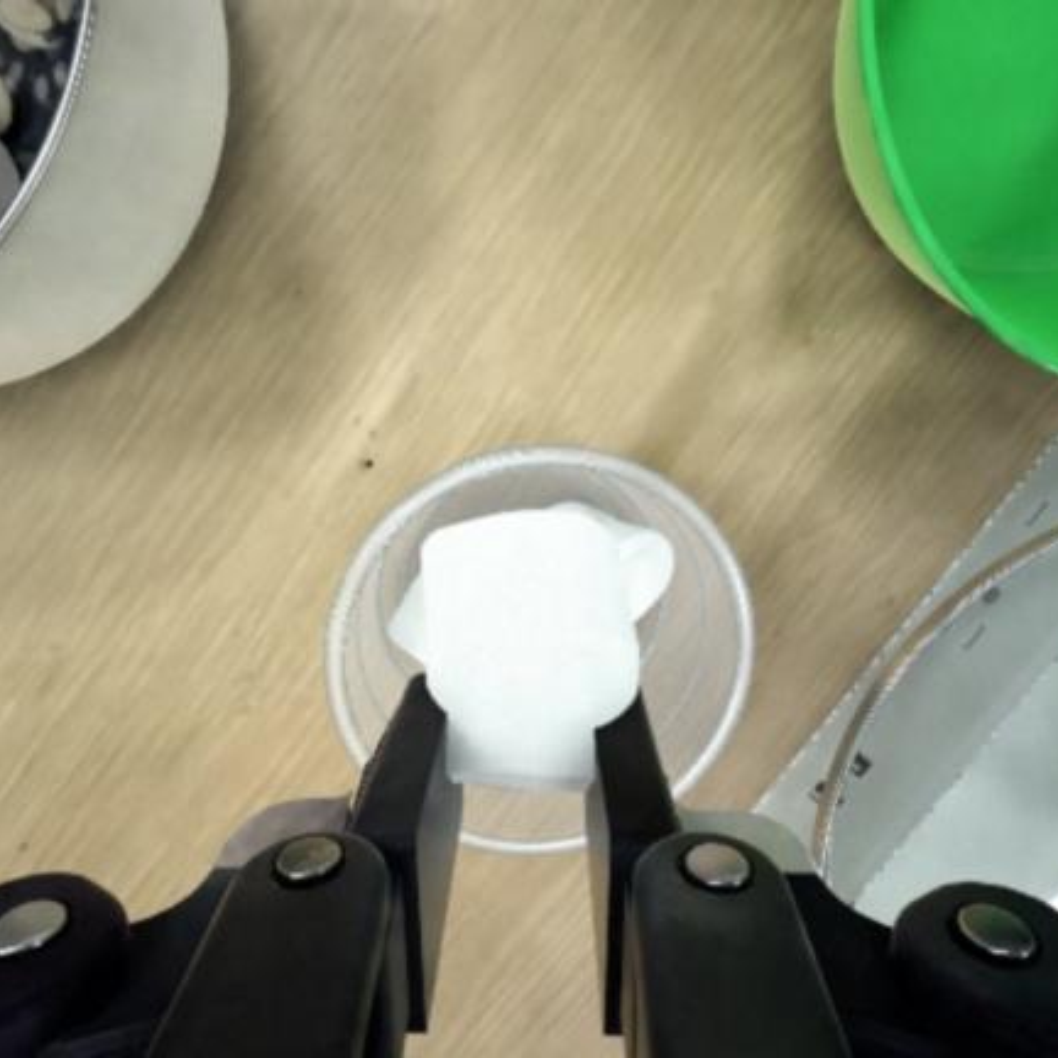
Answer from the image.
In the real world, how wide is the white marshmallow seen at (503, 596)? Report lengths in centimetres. 2.6
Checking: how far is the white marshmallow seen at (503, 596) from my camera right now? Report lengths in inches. 3.6
